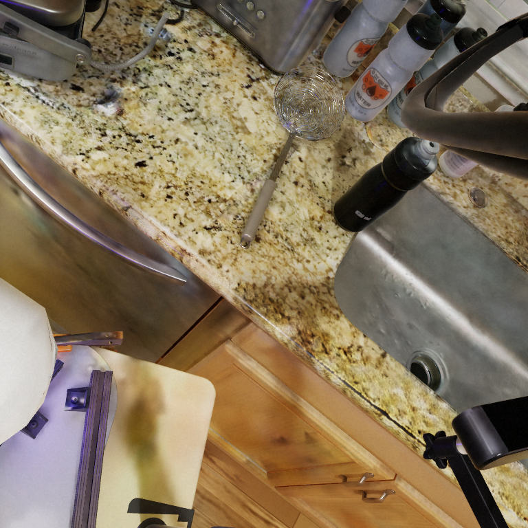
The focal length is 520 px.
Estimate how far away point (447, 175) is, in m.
1.073
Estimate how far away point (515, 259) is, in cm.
107.0
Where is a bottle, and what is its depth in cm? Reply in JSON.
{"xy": [364, 16], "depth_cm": 93.8}
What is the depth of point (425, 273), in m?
1.226
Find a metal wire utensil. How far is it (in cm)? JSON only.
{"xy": [257, 214], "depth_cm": 81.3}
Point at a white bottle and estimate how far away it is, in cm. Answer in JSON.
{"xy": [403, 52], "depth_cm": 87.8}
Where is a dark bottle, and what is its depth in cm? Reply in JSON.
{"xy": [394, 183], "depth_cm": 76.7}
